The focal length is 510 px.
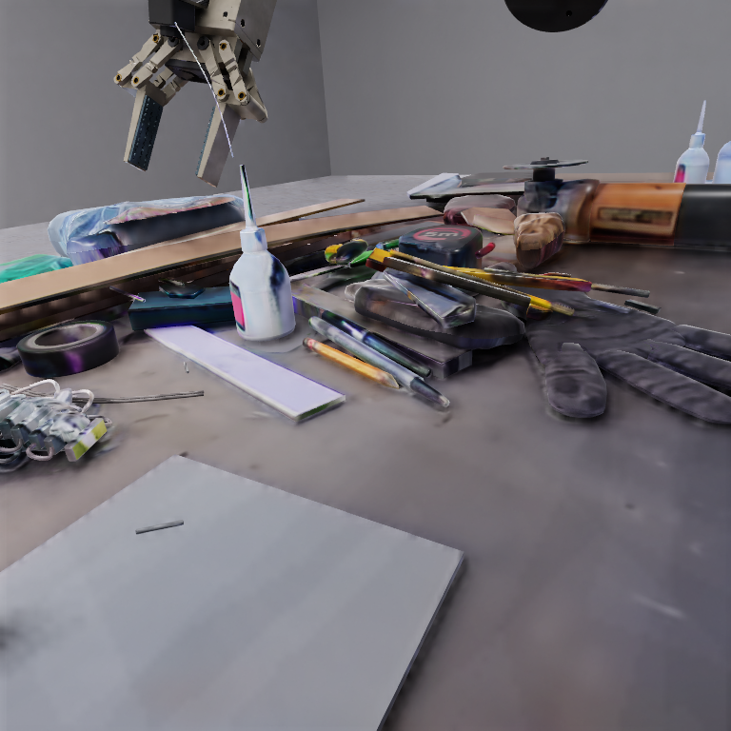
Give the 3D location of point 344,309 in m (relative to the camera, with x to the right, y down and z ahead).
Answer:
(-0.016, -0.041, 0.376)

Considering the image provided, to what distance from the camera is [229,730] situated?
0.402ft

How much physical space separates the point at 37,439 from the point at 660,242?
0.580 m

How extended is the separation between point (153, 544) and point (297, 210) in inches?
20.79

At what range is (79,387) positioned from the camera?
0.312m

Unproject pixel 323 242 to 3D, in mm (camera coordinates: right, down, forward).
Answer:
(-54, -156, 640)

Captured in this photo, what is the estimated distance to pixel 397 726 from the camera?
124mm

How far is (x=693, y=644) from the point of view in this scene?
0.139 metres

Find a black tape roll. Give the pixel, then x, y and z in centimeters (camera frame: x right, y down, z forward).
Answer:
(64, 353), at (-19.2, -0.8, 32.2)

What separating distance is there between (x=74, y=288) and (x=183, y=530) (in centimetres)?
27.5

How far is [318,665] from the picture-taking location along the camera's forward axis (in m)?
0.136

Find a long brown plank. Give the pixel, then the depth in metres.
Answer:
(225, 246), 0.479 metres

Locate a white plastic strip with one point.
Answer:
(309, 394)

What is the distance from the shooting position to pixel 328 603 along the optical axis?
0.504ft

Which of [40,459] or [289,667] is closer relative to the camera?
[289,667]

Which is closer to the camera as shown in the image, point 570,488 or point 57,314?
point 570,488

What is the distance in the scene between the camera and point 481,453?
0.739 feet

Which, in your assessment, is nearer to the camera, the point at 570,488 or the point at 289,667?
the point at 289,667

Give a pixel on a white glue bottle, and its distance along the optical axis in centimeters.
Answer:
[276, 318], 35.7 centimeters

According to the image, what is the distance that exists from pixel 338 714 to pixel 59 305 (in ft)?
1.324

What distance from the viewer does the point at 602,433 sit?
234mm

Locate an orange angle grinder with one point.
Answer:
(704, 217)
